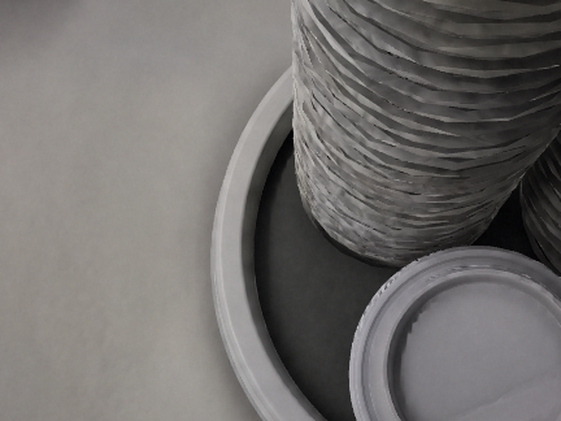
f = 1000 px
<question>How far off is the plastic lid near <538, 396> from whoever took this picture?</question>
<answer>33.1 cm</answer>
<question>How far off is the spot at pixel <557, 64> from whoever took this picture?</question>
<answer>20.6 cm</answer>
<question>How far off is the spot at pixel <321, 242> from whoever took this picture?</question>
<answer>41.6 cm</answer>
<question>How far off is the spot at pixel <523, 269> from whoever took this picture?</question>
<answer>35.0 cm</answer>
<question>How far off is the spot at pixel <288, 347> from whoever took this picture?</question>
<answer>40.5 cm</answer>
